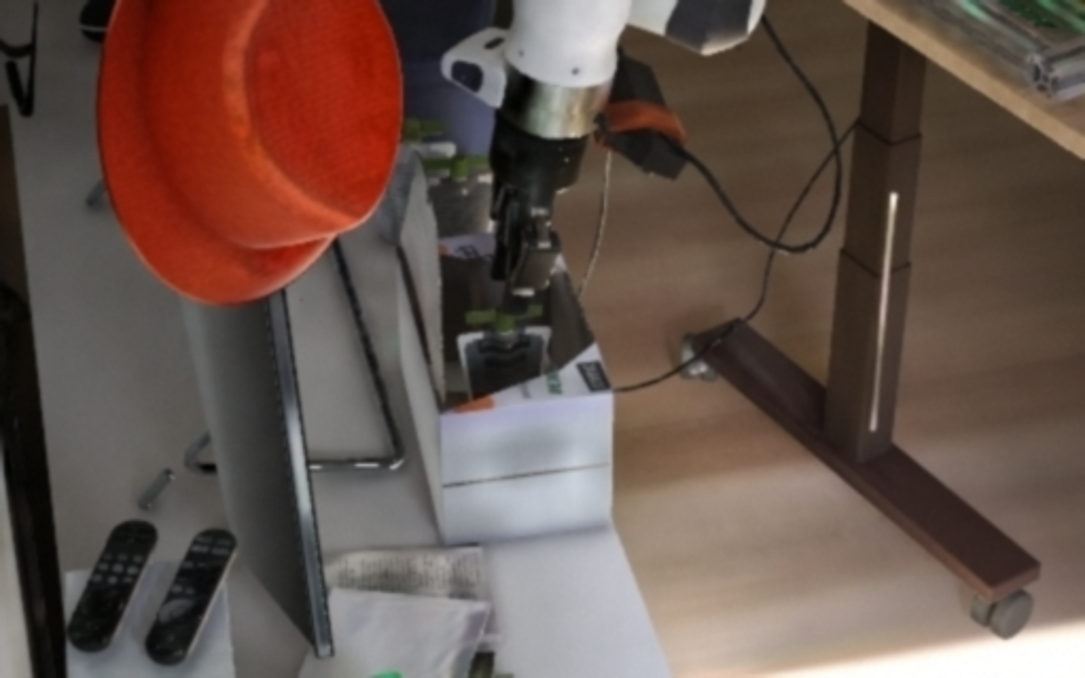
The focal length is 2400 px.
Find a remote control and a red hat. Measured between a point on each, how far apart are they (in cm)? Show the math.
Remote control: pixel (170, 645), depth ~ 163.2 cm
Red hat: pixel (185, 130), depth ~ 143.6 cm
Gap in the image plane ~ 33.5 cm
Depth gap = 163.2 - 143.6 = 19.6 cm
Total distance = sqrt(gap in the image plane**2 + depth gap**2) = sqrt(33.5**2 + 19.6**2) = 38.8 cm
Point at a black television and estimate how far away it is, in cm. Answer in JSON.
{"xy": [259, 376], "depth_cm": 165.9}
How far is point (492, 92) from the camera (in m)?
1.84
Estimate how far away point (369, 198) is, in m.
1.49
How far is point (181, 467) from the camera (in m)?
2.02
